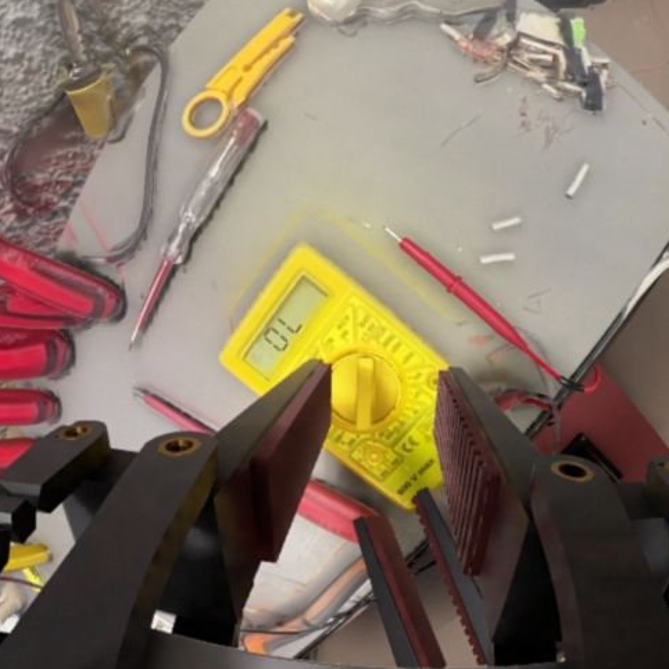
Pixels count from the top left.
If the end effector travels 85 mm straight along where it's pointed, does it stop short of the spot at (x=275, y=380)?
no

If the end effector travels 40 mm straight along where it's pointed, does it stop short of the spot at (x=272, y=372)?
yes

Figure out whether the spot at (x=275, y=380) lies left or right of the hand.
Left, no doubt.

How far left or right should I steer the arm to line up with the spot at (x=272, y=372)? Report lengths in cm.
5.3 cm to the left, approximately.

